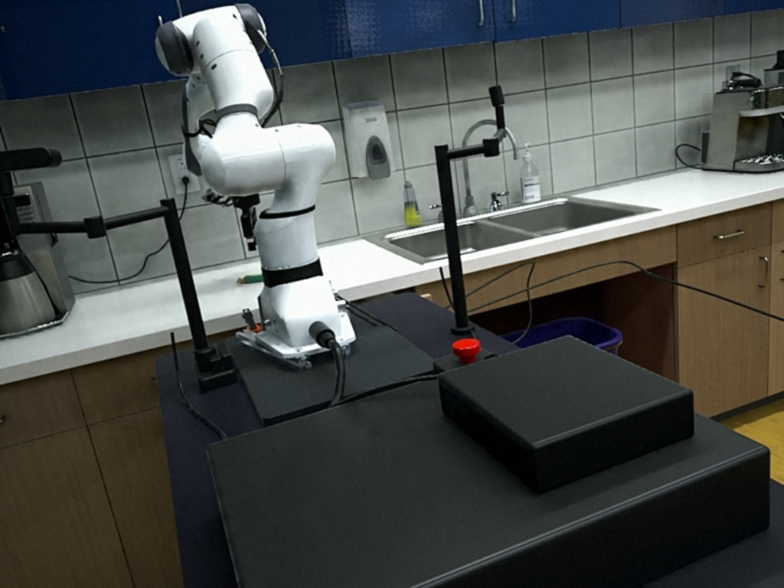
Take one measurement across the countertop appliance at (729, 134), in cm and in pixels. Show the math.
Actual span ≈ 30.1 cm
Edges: (729, 90), (729, 172)
Apparent span = 172 − 90 = 82 px
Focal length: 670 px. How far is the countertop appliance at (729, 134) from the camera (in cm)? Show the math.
Distance from the camera = focal length × actual span ÷ apparent span = 670 × 30.1 ÷ 82 = 245.9 cm
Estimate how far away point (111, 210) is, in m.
2.060
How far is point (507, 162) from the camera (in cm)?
250.8
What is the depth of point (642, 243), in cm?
207.2
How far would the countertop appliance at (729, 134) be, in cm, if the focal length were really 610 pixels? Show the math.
Distance from the camera = focal length × actual span ÷ apparent span = 610 × 30.1 ÷ 82 = 223.9 cm
